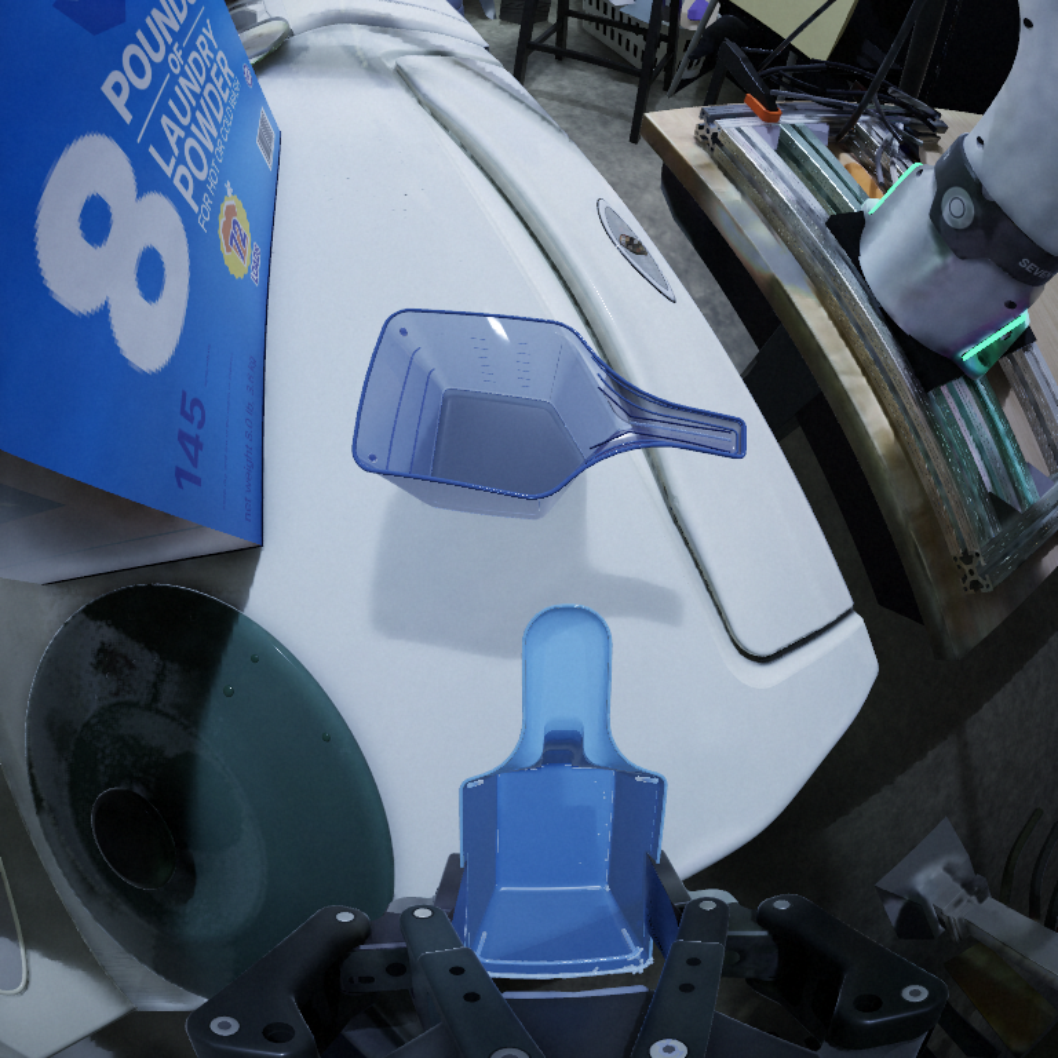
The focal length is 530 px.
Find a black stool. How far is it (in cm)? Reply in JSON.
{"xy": [526, 21], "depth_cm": 107.0}
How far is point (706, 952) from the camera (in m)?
0.080
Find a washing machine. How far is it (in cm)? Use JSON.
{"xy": [763, 544], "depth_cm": 26.7}
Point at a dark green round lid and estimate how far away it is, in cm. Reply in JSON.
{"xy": [186, 820], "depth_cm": 19.2}
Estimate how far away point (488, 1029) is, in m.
0.060
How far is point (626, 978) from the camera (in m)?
1.007
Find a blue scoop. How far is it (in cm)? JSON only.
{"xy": [455, 411], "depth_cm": 23.3}
